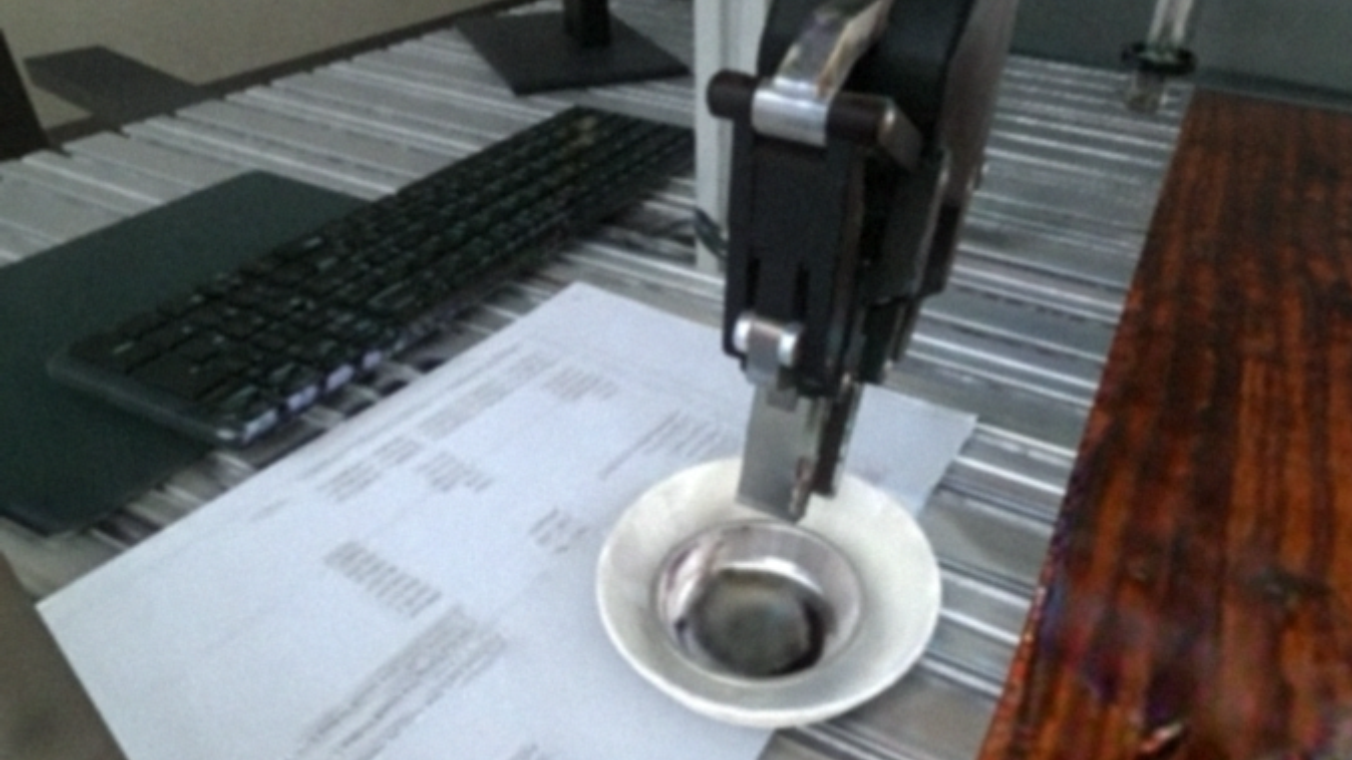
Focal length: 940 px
Roughly how far is the small steel dish near (803, 604) from the black keyboard near (253, 365) in the actual scene? -> ~24.4 centimetres.
Please compare the small steel dish near (803, 604) and the black keyboard and say which is nearer to the camera. -> The small steel dish.
Please work out how wide the small steel dish near (803, 604) is. -> ~6.4 centimetres.
